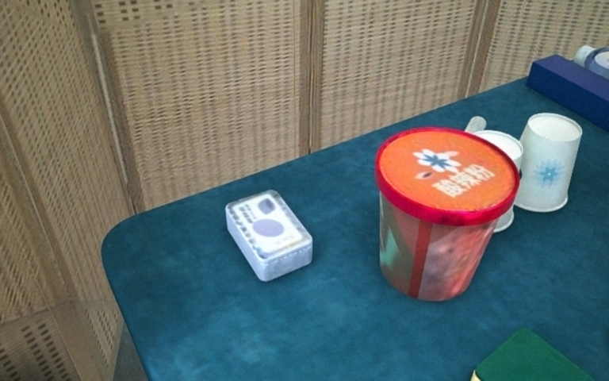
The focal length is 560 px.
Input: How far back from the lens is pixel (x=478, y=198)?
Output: 0.440 m.
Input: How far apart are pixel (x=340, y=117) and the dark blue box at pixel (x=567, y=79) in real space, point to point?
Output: 0.822 m.
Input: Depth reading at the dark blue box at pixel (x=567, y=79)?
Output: 0.757 m.
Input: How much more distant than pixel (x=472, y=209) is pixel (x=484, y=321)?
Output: 0.065 m.
